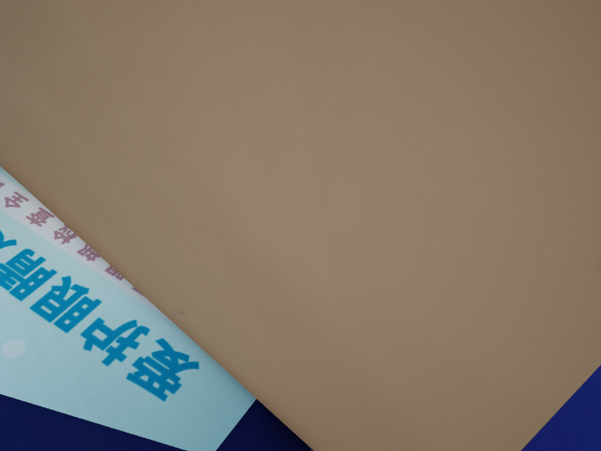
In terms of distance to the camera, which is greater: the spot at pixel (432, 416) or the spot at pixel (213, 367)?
the spot at pixel (213, 367)
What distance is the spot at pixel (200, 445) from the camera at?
about 21.7 in
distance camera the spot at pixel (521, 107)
about 10.6 in
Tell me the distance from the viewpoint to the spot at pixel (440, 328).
about 14.6 in
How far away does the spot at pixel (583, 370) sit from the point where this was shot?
about 12.4 in
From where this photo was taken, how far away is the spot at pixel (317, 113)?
about 13.9 in
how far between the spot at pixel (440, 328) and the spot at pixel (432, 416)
about 3.2 in
